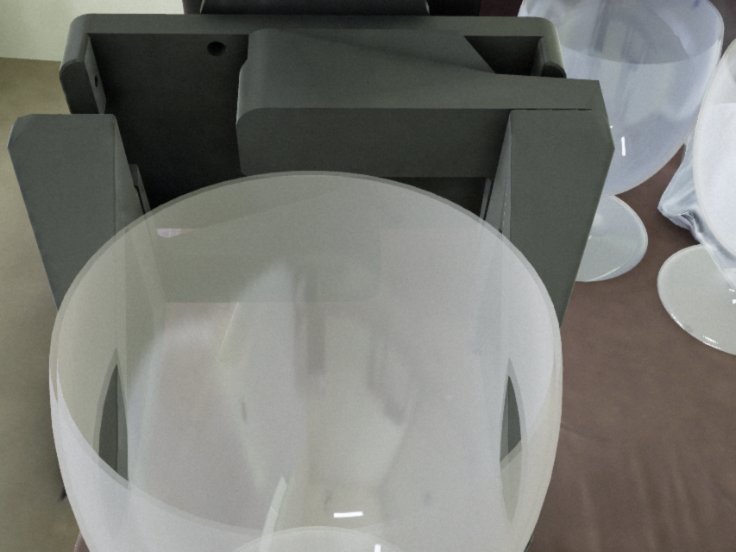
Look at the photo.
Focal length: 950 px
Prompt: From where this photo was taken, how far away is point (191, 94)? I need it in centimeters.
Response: About 20.3 centimeters

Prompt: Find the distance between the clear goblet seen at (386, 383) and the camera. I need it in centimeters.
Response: About 19.0 centimeters

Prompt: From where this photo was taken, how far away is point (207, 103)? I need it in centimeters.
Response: About 20.5 centimeters

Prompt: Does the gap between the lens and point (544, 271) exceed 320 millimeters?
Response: No

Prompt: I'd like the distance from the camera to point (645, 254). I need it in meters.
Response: About 0.412 meters

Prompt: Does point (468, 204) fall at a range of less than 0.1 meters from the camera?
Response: No

